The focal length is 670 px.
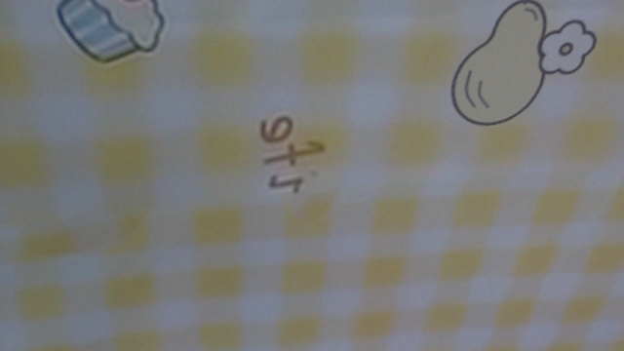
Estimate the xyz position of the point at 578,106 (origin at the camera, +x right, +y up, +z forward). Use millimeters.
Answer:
(132, 34, 330)

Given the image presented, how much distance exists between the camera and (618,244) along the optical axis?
1.289 feet

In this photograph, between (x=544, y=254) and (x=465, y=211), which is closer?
(x=465, y=211)

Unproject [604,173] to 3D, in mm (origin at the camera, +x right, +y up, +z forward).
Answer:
(157, 1, 358)

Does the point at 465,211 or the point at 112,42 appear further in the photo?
the point at 465,211

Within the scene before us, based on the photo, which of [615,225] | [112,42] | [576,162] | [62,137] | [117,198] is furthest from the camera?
[615,225]

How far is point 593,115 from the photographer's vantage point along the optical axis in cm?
33.5

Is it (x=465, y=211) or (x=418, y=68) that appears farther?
(x=465, y=211)

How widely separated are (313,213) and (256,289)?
0.060 metres

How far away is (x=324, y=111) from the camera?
0.312 metres

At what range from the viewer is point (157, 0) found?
268mm

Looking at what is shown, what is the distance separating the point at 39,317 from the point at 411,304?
8.26 inches

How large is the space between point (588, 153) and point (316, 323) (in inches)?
7.11

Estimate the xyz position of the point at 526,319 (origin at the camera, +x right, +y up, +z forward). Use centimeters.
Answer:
(13.7, -9.2, 42.7)

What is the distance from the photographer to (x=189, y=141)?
31.0 centimetres

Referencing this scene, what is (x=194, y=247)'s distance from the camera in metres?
0.347

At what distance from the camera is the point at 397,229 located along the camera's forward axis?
1.184ft

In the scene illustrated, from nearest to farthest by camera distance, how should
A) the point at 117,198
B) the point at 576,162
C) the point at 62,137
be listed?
the point at 62,137 → the point at 117,198 → the point at 576,162

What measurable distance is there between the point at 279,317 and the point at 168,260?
0.079m

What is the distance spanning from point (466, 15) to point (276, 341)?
0.730 ft

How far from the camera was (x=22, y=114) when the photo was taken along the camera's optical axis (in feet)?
0.934

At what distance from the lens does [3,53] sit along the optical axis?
0.878 ft

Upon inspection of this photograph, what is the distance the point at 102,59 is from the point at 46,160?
0.057m
